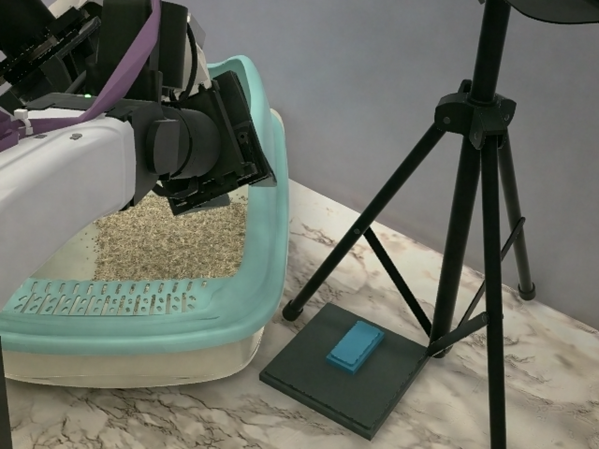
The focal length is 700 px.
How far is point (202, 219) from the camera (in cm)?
88.6
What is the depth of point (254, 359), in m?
0.724
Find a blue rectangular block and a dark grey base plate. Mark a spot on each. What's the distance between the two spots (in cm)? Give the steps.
Blue rectangular block: at (348, 350), depth ≈ 70.1 cm
Dark grey base plate: at (373, 385), depth ≈ 67.9 cm
Difference in the image plane ≈ 3.8 cm
Depth difference = 70.1 − 67.9 = 2.2 cm
Distance = √(difference in the image plane² + depth difference²) = √(3.8² + 2.2²) = 4.4 cm
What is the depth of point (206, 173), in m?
0.594
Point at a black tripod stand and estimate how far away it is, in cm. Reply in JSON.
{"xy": [489, 123], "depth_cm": 53.0}
